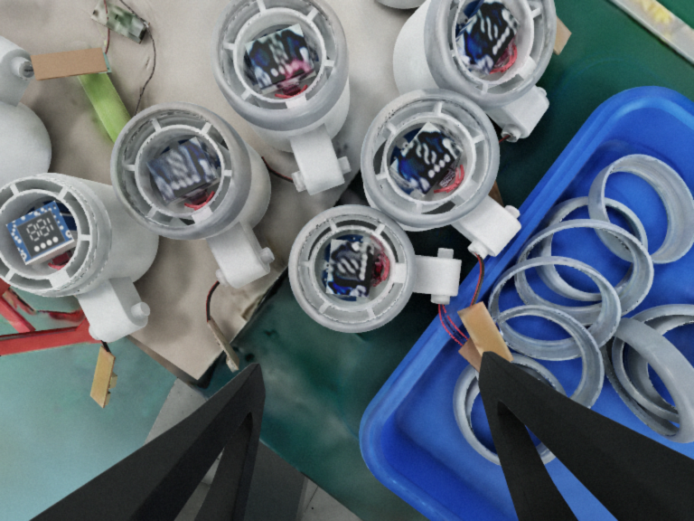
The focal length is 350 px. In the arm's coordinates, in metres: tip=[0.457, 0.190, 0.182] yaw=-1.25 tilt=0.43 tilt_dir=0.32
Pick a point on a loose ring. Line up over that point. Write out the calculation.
Loose ring: pixel (670, 192)
Going straight down, the gripper lands at: (363, 316)
Error right in the picture: about 0.174 m
Error up in the picture: about 0.066 m
Picture right, in the arm's axes = (cos(yaw), sin(yaw)) = (cos(-1.25), sin(-1.25)) = (0.315, -0.949)
Picture up, in the arm's axes = (-sin(yaw), cos(yaw)) = (0.949, 0.315)
Move = error right * picture right + error up * picture up = 0.174 * (0.315, -0.949) + 0.066 * (0.949, 0.315) = (0.117, -0.144) m
New position = tip + move = (0.457, 0.190) + (0.117, -0.144) = (0.574, 0.046) m
Distance to move = sqrt(0.117^2 + (-0.144)^2) = 0.186 m
Lined up already (within 0.02 m)? 0.186 >= 0.02, so no
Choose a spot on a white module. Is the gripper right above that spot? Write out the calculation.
White module: pixel (55, 244)
Going straight down, the gripper lands at: (363, 316)
Error right in the picture: about -0.138 m
Error up in the picture: about 0.048 m
Picture right, in the arm's axes = (cos(yaw), sin(yaw)) = (cos(-1.25), sin(-1.25)) = (0.315, -0.949)
Picture up, in the arm's axes = (-sin(yaw), cos(yaw)) = (0.949, 0.315)
Move = error right * picture right + error up * picture up = -0.138 * (0.315, -0.949) + 0.048 * (0.949, 0.315) = (0.002, 0.146) m
New position = tip + move = (0.457, 0.190) + (0.002, 0.146) = (0.459, 0.336) m
Distance to move = sqrt(0.002^2 + 0.146^2) = 0.146 m
Lined up (within 0.02 m)? 0.146 >= 0.02, so no
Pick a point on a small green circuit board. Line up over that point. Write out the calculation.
Small green circuit board: pixel (122, 22)
Going straight down, the gripper lands at: (363, 316)
Error right in the picture: about -0.130 m
Error up in the picture: about 0.174 m
Picture right, in the arm's axes = (cos(yaw), sin(yaw)) = (cos(-1.25), sin(-1.25)) = (0.315, -0.949)
Picture up, in the arm's axes = (-sin(yaw), cos(yaw)) = (0.949, 0.315)
Move = error right * picture right + error up * picture up = -0.130 * (0.315, -0.949) + 0.174 * (0.949, 0.315) = (0.124, 0.178) m
New position = tip + move = (0.457, 0.190) + (0.124, 0.178) = (0.581, 0.368) m
Distance to move = sqrt(0.124^2 + 0.178^2) = 0.217 m
Lined up already (within 0.02 m)? 0.217 >= 0.02, so no
